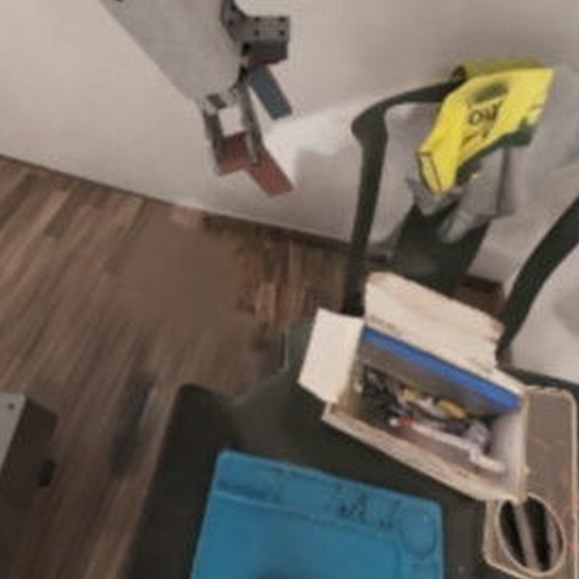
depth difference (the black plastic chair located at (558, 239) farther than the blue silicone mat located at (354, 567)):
27.0 cm
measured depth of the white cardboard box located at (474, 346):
54.6 cm
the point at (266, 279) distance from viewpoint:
142.6 cm
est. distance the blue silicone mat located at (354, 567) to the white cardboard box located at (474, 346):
24.8 cm
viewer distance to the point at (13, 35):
91.2 cm
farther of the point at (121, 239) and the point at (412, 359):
The point at (121, 239)
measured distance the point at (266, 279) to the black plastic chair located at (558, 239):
85.5 cm
